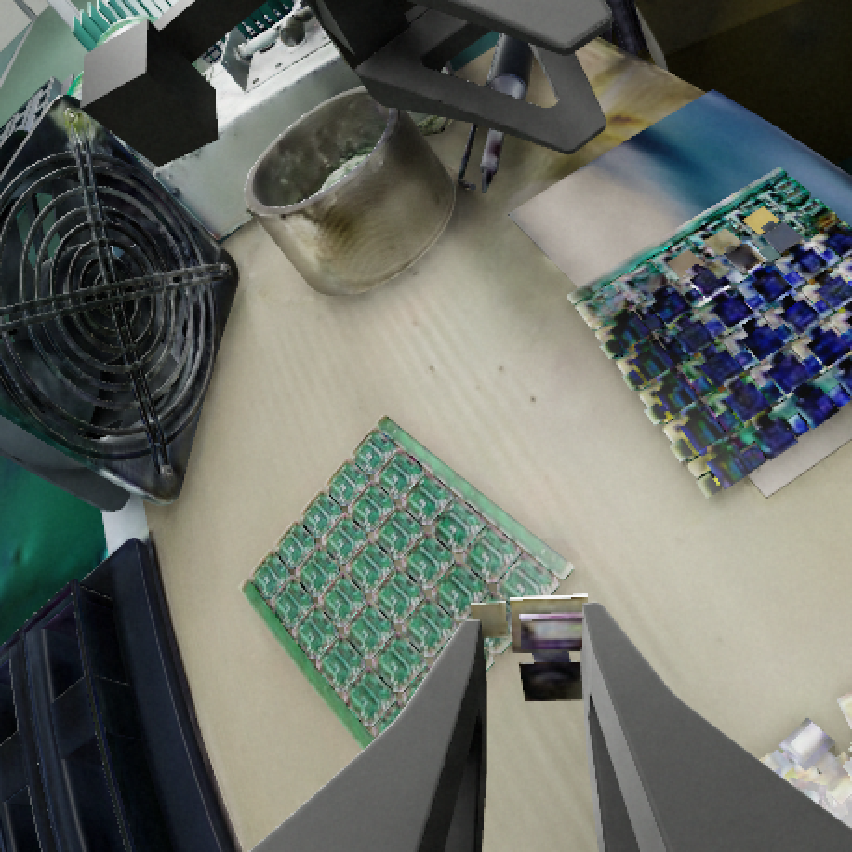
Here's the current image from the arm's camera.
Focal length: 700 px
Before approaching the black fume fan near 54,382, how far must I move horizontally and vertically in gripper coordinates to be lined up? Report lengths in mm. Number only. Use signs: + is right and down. (-222, 29)
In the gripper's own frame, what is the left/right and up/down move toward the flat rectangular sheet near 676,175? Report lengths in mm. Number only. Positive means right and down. (73, -46)
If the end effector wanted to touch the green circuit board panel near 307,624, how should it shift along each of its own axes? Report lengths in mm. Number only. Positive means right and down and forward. (-86, 109, 114)
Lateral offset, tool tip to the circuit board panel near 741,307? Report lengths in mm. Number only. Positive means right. 84
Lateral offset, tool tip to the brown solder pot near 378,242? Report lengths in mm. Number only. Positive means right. -67
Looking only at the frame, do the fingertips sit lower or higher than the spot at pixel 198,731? higher
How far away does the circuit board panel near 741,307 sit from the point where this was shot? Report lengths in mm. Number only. 256
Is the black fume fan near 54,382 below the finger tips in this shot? no
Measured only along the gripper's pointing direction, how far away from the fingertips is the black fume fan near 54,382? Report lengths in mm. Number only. 177
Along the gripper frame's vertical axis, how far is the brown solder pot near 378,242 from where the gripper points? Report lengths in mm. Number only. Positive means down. -13
